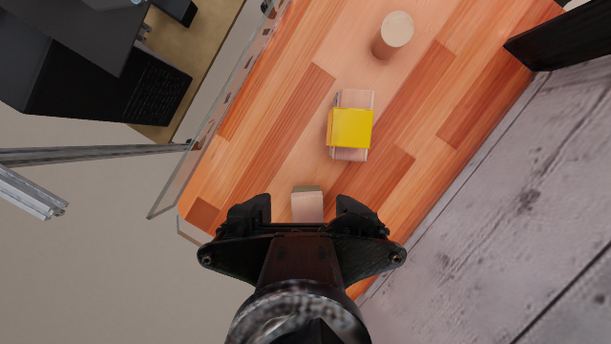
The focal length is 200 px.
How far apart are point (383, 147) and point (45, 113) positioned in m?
0.492

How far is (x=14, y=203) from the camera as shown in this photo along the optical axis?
0.771 feet

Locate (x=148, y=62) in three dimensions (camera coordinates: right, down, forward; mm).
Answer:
(-318, -222, 406)

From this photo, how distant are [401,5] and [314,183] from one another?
197 mm

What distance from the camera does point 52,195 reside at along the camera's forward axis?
0.823 ft

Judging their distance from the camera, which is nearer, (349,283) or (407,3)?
(349,283)

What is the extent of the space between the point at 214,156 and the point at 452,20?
27.9 centimetres

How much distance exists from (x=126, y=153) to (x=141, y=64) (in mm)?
193

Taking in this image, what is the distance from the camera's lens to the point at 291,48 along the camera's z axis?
0.666ft

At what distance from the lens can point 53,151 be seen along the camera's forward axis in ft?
1.026

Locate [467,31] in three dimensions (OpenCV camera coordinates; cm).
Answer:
(16.0, -14.0, 19.9)

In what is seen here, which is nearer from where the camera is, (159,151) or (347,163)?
(347,163)

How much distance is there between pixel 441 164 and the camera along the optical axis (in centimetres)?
22.0

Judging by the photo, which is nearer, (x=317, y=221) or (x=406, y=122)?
(x=317, y=221)

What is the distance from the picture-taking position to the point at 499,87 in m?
0.207

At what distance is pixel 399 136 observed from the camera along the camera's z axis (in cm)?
21.6

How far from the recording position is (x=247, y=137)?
0.714 feet

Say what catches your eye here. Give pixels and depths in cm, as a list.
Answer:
- wooden cylinder (394, 29): 17.2 cm
- yellow block (339, 126): 14.3 cm
